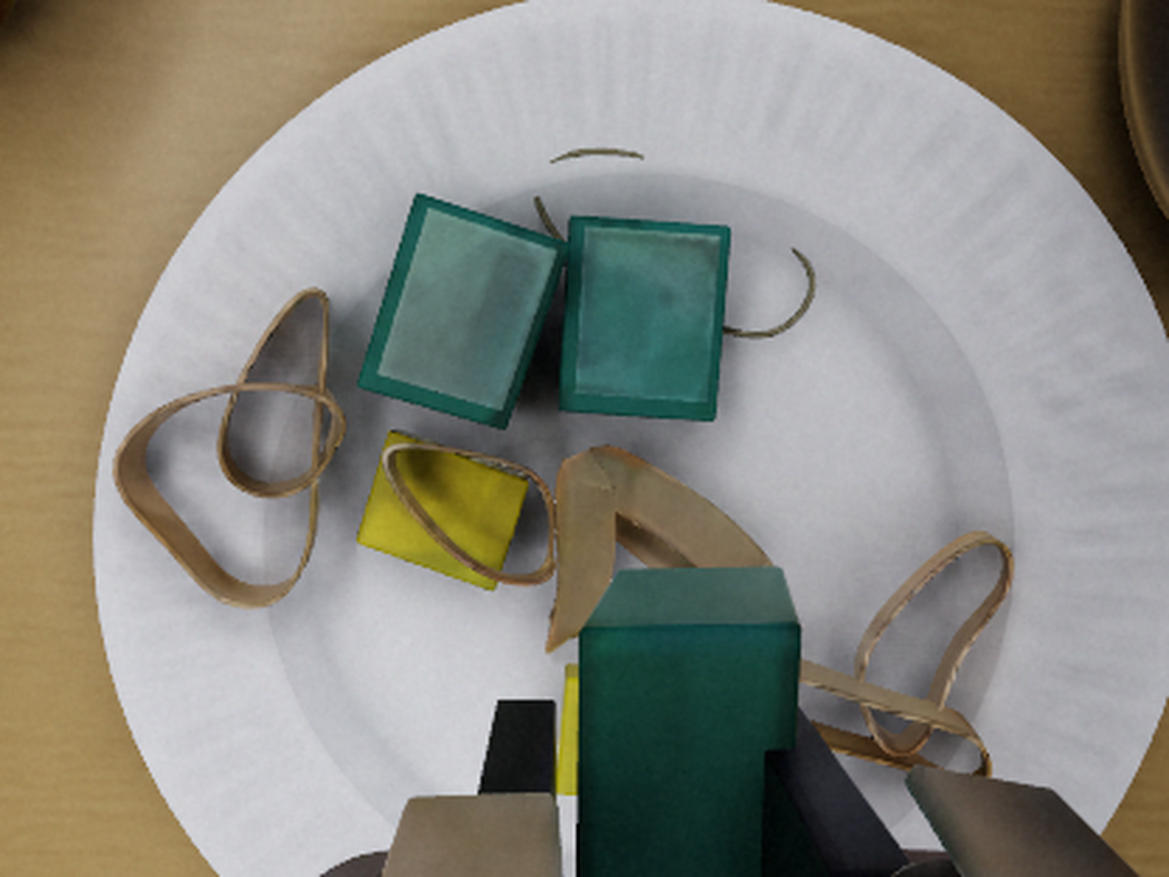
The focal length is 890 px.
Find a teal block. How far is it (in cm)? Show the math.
Position in the image: (698, 799)
Edge pixels: (576, 757), (764, 757)
Apparent span = 764 − 576 = 188 px
True span ≈ 1.9 cm
Depth = focal length × true span ÷ apparent span = 890 × 1.9 ÷ 188 = 9.0 cm
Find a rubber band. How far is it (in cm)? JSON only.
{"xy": [650, 501], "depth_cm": 18.3}
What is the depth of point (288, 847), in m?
0.191
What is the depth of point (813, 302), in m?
0.197
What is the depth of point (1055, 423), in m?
0.182
